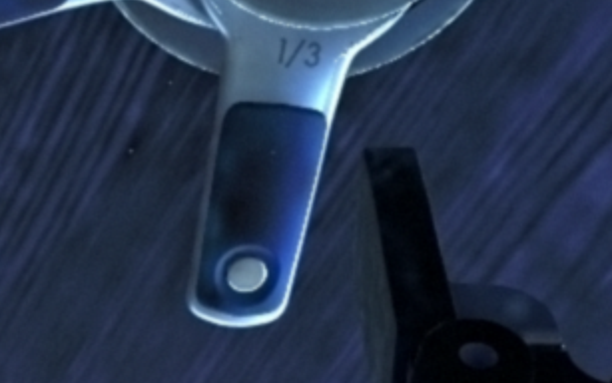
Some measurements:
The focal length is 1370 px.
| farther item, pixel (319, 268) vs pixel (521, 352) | pixel (319, 268) |
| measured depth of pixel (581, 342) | 40.4 cm |
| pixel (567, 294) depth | 39.3 cm |
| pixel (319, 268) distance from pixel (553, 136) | 7.1 cm |
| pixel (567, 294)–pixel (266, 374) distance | 8.8 cm |
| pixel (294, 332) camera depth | 39.1 cm |
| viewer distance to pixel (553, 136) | 36.1 cm |
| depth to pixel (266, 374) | 39.9 cm |
